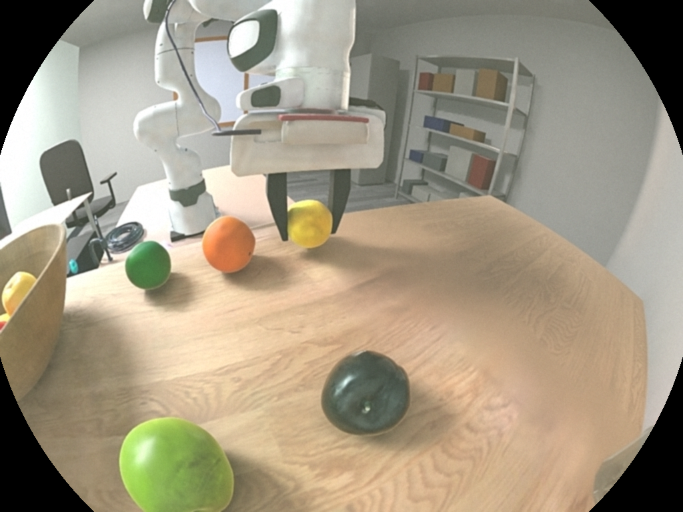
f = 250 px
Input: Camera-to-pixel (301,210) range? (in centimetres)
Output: About 31.9 cm
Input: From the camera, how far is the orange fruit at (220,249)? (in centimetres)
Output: About 26.5 cm
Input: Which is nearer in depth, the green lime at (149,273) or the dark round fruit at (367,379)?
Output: The dark round fruit
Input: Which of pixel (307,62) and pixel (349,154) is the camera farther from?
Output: Pixel (349,154)
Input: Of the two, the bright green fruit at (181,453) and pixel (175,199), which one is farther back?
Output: Pixel (175,199)
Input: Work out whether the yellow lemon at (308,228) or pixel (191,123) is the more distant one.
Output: Pixel (191,123)
